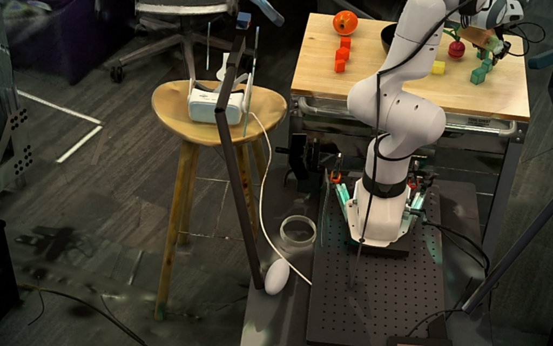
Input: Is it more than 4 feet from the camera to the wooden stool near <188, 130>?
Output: yes
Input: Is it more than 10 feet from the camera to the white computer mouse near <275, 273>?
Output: no
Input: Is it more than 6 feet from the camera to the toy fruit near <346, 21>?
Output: yes
